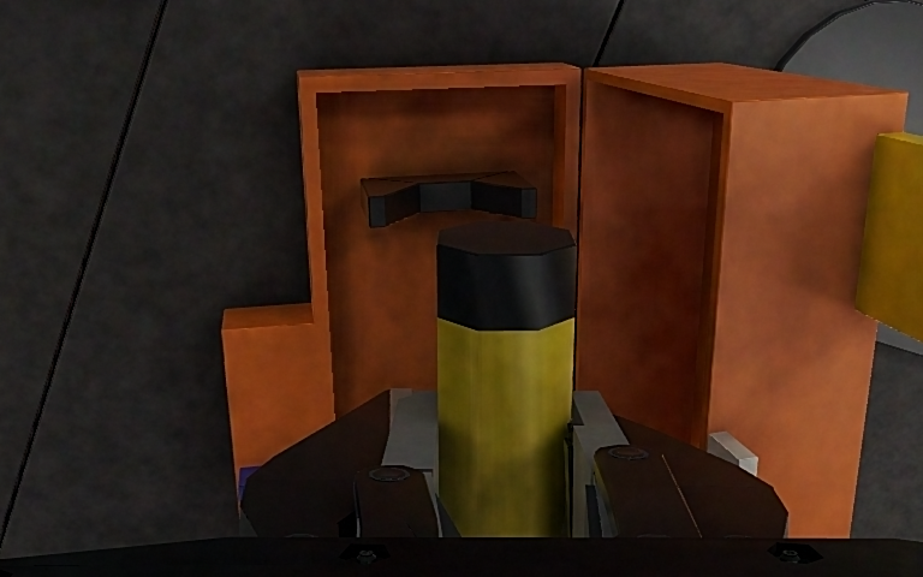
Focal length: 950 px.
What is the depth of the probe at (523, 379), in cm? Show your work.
True span ~ 1.8 cm
Endpoints: (437, 379), (572, 379)
Span in pixels = 572 - 437 = 135 px
Distance = focal length * true span / span in pixels = 950 * 1.8 / 135 = 12.7 cm
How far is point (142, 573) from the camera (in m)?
0.052
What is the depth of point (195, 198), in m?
0.190
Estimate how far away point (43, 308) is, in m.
0.191
